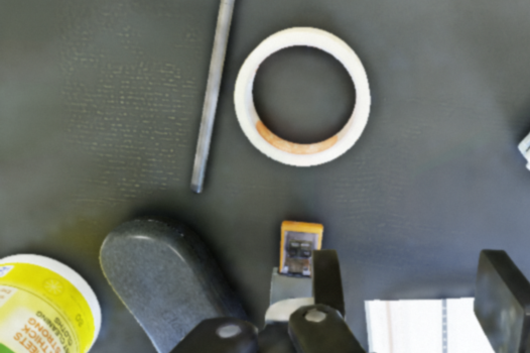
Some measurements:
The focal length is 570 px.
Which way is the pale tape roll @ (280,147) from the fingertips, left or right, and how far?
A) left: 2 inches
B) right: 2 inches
A

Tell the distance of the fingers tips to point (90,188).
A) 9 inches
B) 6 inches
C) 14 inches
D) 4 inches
C

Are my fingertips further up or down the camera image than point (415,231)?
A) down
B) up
A

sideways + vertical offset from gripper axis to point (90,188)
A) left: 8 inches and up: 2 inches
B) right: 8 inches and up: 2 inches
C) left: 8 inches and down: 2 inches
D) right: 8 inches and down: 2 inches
C

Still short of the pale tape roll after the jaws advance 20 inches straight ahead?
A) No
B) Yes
A

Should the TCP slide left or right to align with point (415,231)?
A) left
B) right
B

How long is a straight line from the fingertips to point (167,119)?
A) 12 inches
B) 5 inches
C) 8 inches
A

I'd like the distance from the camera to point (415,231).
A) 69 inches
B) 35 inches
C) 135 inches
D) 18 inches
D

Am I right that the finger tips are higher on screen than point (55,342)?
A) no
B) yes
B

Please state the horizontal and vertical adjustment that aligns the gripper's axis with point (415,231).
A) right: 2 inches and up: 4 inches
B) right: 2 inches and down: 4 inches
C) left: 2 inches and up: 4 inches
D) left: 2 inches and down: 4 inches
B

